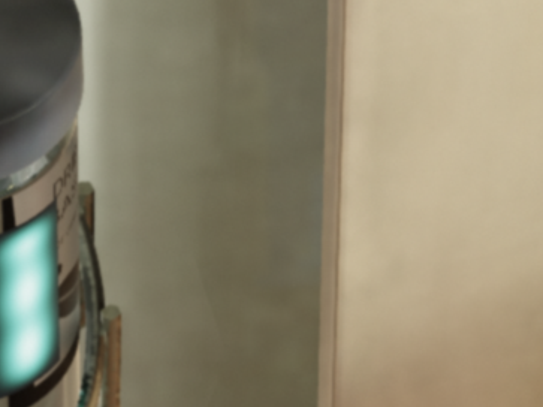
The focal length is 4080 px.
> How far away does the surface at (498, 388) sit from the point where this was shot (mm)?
700 mm
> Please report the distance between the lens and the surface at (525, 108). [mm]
654 mm
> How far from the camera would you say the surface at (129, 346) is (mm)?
831 mm
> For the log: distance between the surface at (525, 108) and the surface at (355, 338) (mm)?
57 mm
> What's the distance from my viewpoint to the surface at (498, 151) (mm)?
660 mm
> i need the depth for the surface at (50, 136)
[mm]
617 mm
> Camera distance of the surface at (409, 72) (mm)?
646 mm
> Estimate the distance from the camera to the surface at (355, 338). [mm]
687 mm
